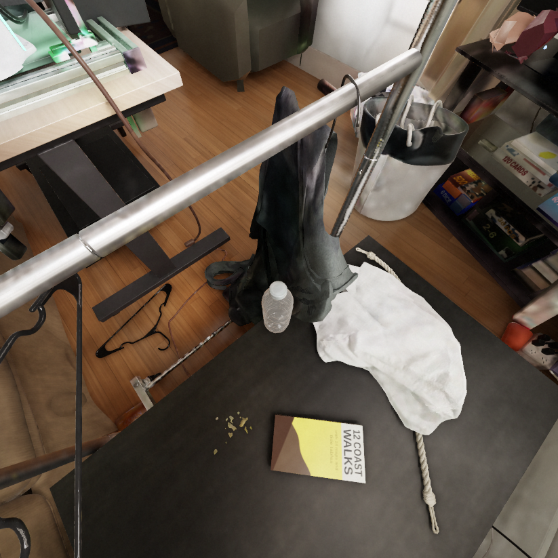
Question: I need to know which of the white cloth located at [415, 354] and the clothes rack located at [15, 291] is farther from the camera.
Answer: the white cloth

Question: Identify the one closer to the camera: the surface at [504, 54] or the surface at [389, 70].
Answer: the surface at [389, 70]

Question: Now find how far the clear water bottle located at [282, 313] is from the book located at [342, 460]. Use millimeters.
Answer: 300 millimetres

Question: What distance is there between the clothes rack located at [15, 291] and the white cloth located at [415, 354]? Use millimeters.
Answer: 559 millimetres

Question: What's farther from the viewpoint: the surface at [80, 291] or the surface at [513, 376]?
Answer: the surface at [513, 376]

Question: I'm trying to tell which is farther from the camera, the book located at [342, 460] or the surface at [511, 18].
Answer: the surface at [511, 18]

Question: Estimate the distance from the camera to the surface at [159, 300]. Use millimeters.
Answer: 1023 millimetres

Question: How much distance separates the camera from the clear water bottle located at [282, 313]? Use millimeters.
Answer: 401 millimetres

